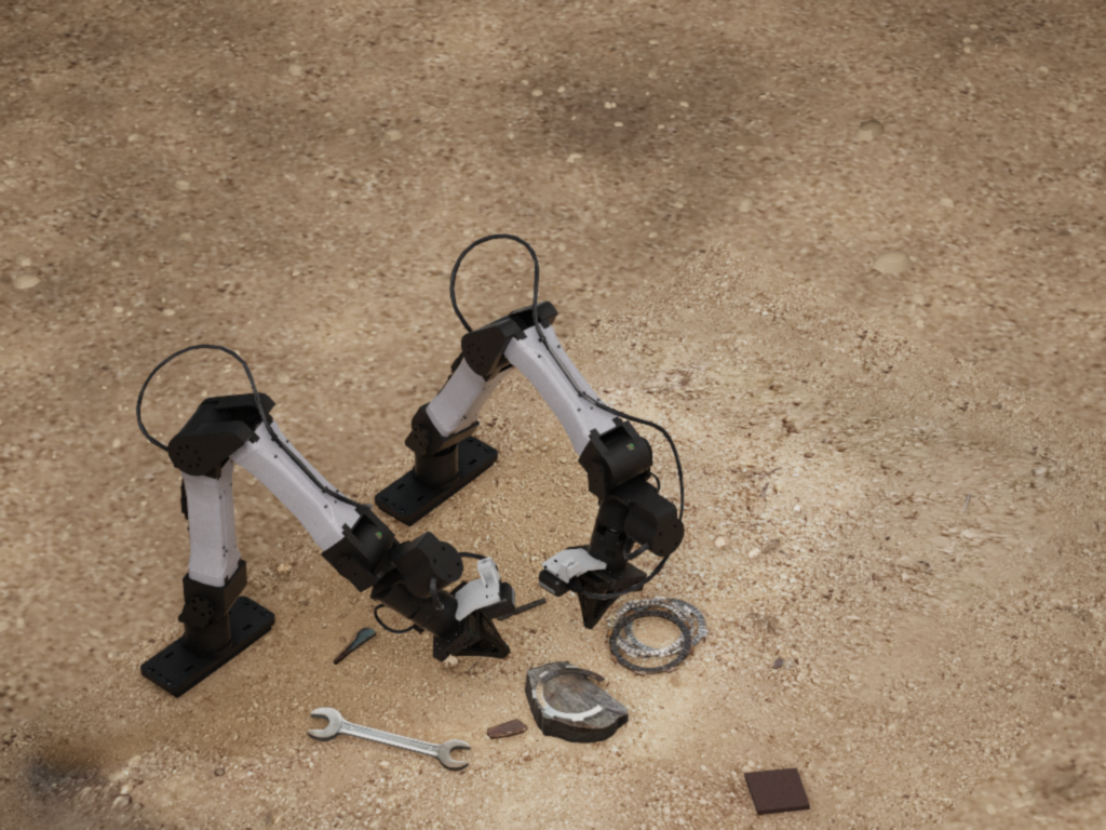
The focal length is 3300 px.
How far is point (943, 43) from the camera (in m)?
5.751
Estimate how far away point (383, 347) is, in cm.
506.9
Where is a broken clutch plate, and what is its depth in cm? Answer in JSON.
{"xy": [537, 695], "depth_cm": 443.2}
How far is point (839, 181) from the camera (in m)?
5.415
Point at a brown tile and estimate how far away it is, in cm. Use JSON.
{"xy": [767, 792], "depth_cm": 431.9}
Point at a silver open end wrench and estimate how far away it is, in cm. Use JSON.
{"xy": [442, 751], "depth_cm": 438.5}
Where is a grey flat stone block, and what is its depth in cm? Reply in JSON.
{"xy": [595, 726], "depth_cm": 439.9}
